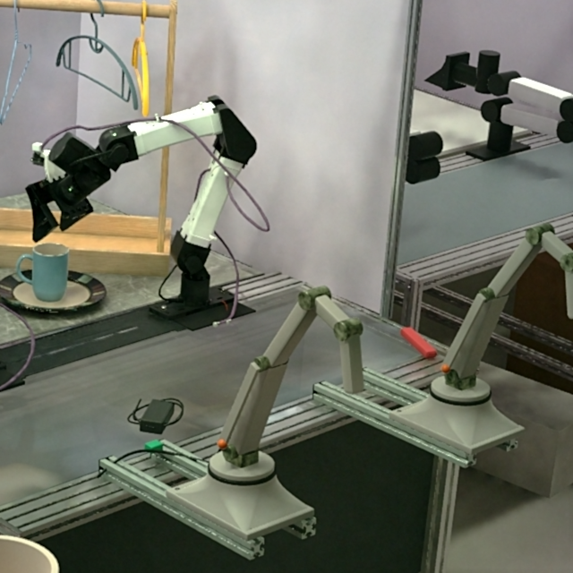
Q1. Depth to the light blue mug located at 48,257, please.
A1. roughly 3.89 m

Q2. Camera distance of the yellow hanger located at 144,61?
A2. roughly 3.99 m

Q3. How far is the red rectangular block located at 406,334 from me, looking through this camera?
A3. roughly 3.90 m

